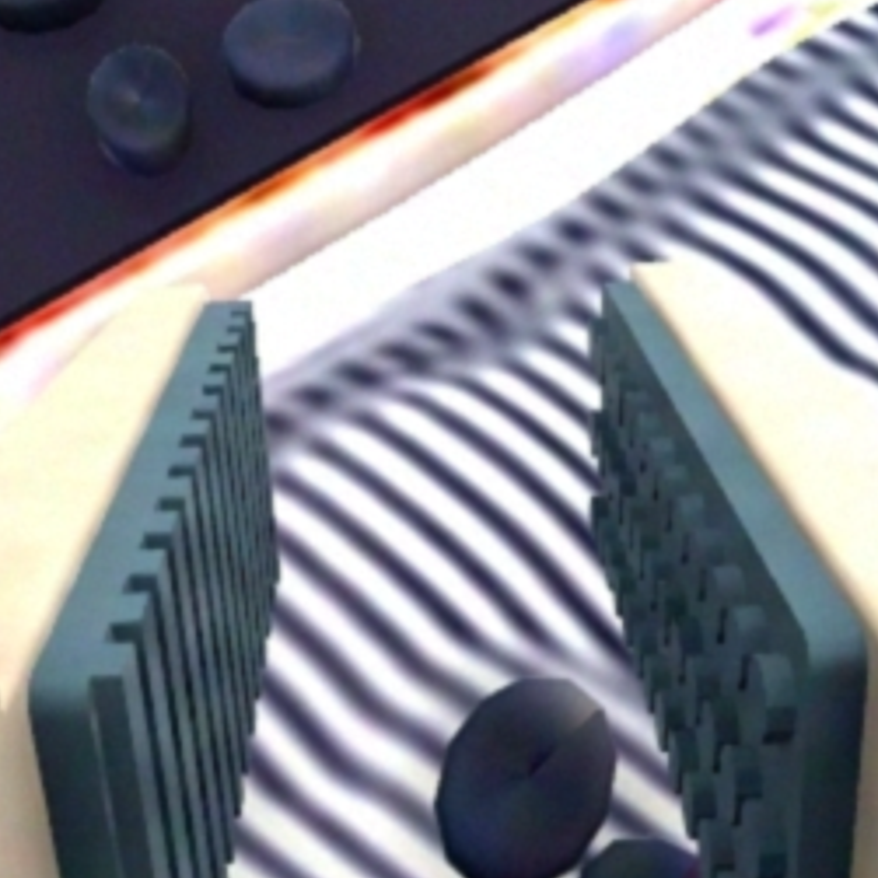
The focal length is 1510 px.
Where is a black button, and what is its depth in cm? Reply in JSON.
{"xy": [557, 788], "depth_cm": 12.3}
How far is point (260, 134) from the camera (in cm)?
16.3
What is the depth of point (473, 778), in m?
0.123
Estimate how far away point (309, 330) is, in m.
0.164
